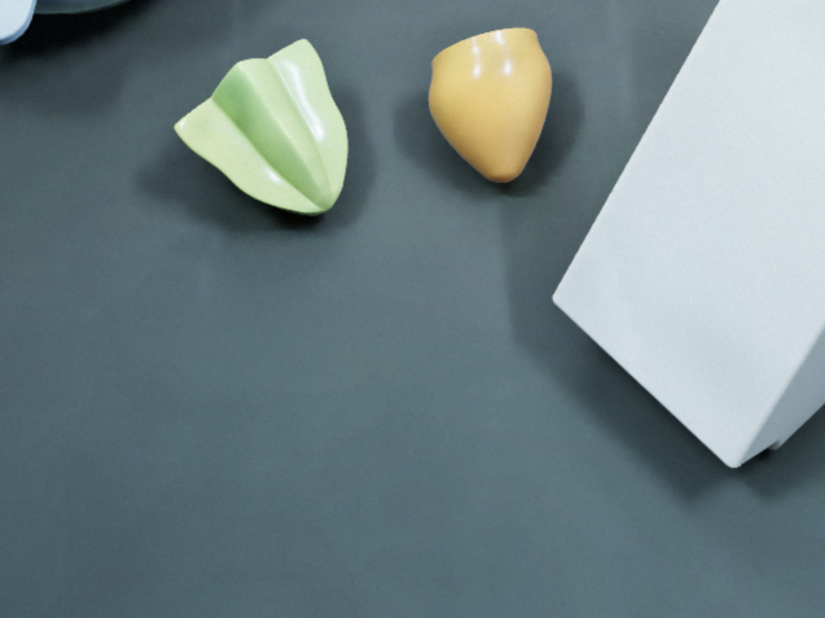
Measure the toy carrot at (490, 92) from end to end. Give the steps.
Physical size ≈ 4.5 cm
Endpoints: (490, 32), (490, 180)
Apparent size = 180 - 32 = 148 px
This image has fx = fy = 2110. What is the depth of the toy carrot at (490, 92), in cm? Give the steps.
Depth = focal length · physical size / apparent size = 2110 · 4.5 / 148 = 64.2 cm
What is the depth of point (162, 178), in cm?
65.3
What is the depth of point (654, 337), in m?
0.59
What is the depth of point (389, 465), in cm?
60.9
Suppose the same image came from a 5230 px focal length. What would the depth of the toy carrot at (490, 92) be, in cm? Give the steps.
Depth = focal length · physical size / apparent size = 5230 · 4.5 / 148 = 159.0 cm
